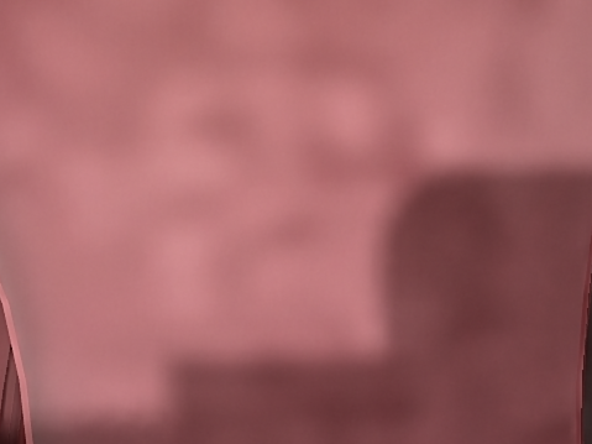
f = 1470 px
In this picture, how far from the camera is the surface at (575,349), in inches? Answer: 5.3 in
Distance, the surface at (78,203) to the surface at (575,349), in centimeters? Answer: 4.7 cm
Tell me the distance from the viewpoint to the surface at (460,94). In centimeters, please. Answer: 12.7 cm
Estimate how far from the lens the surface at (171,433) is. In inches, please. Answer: 5.3 in
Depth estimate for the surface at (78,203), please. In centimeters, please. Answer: 12.7 cm
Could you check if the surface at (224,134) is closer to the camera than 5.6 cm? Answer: No
